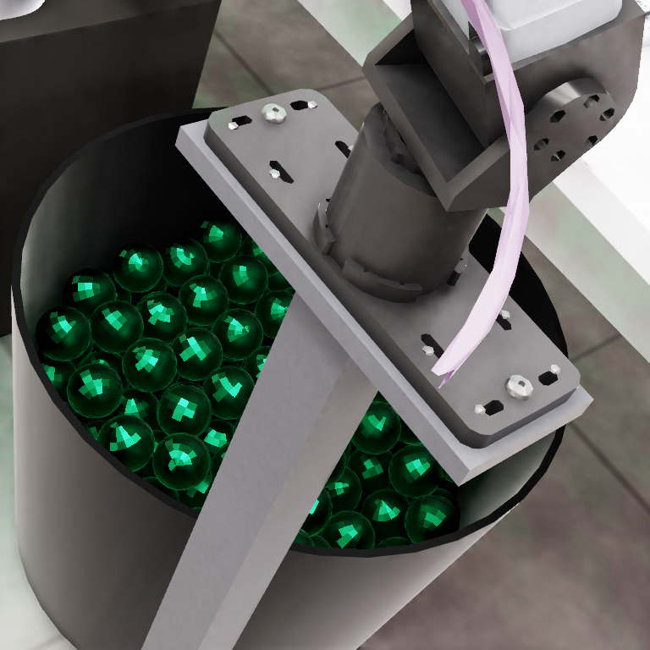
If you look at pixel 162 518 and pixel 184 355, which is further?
pixel 184 355

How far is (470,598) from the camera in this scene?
1312 mm

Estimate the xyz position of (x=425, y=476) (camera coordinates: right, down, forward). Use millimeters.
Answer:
(94, 141, 1073)

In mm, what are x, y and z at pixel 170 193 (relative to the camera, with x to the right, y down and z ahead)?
(-158, -135, 1179)

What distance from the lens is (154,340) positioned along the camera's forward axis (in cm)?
106.9

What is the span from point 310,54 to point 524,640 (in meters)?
1.029

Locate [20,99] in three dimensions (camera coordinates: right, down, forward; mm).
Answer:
(-284, -210, 1073)

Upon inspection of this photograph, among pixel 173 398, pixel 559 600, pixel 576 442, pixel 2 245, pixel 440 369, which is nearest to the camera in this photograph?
pixel 440 369

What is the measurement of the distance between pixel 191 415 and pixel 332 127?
1.752 feet

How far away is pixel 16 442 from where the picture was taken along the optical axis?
1.042 meters

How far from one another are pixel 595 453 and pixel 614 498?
0.223 feet

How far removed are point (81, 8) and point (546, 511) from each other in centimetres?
80.9

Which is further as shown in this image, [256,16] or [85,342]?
[256,16]

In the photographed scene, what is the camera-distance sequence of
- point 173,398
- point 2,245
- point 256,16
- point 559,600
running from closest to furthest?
point 173,398
point 2,245
point 559,600
point 256,16

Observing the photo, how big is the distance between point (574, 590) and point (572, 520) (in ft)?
0.326

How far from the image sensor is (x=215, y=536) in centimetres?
68.0

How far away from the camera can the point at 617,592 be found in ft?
4.527

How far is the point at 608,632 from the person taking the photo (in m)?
1.339

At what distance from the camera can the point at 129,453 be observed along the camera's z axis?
3.253 ft

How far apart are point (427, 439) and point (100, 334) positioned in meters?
0.654

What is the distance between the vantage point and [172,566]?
2.956 ft

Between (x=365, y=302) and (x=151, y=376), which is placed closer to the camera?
(x=365, y=302)

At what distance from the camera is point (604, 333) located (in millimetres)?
1671
